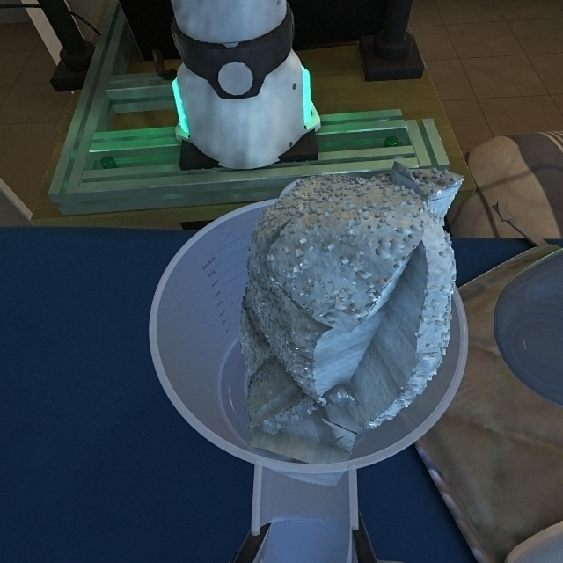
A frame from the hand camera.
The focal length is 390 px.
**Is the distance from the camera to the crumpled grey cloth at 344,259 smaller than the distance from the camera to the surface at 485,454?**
Yes.

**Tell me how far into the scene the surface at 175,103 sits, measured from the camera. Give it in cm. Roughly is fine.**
Approx. 60 centimeters.

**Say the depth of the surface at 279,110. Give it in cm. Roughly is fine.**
Approx. 44 centimeters.

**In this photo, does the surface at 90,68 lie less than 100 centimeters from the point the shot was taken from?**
Yes.

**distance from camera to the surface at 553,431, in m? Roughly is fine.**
Approx. 0.25 meters.

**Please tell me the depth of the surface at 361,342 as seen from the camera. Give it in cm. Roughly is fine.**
Approx. 14 centimeters.

